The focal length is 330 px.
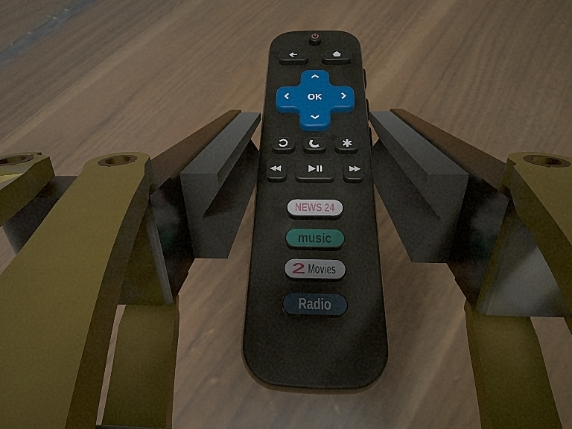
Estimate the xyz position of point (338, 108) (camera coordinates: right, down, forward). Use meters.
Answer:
(0.019, -0.039, 0.121)

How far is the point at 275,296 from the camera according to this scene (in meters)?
0.09

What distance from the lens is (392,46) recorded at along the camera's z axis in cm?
24.5

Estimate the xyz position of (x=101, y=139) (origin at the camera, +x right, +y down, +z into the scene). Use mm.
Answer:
(-121, -49, 218)

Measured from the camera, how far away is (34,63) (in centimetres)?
25.4

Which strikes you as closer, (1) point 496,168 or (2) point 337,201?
(1) point 496,168

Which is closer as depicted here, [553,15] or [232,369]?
[232,369]

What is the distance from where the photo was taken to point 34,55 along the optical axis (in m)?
0.26

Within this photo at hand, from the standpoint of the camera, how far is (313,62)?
135mm

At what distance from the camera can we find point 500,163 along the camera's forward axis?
0.211ft

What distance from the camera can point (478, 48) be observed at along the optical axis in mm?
240

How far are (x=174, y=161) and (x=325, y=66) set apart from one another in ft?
0.30

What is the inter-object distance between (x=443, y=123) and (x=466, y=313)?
0.585ft

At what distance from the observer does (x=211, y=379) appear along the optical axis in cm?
15.1

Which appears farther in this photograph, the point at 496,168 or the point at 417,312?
the point at 417,312

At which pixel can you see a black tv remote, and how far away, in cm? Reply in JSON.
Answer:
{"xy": [309, 98], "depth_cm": 12.3}

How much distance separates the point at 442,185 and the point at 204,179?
1.80 inches

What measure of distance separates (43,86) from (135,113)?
0.263 feet
